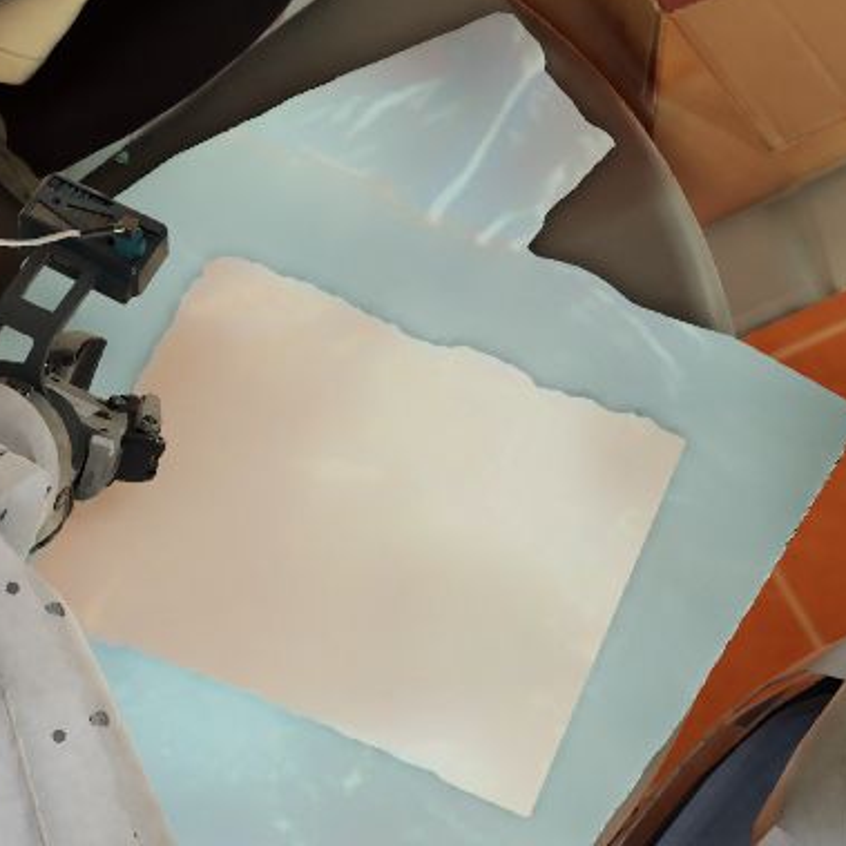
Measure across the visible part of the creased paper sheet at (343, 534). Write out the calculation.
Physical size: about 21.8 cm
Edges: (275, 704), (422, 341)
Size in the image = sqrt((422 - 275)^2 + (704 - 341)^2) = 392 px
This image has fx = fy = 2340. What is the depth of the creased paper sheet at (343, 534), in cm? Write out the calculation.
Depth = focal length * physical size / size in the image = 2340 * 21.8 / 392 = 130.1 cm
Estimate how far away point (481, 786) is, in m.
1.191
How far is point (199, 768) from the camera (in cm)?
119.7
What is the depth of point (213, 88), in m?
1.372
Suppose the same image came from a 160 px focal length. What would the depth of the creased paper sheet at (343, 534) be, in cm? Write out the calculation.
Depth = focal length * physical size / size in the image = 160 * 21.8 / 392 = 8.9 cm
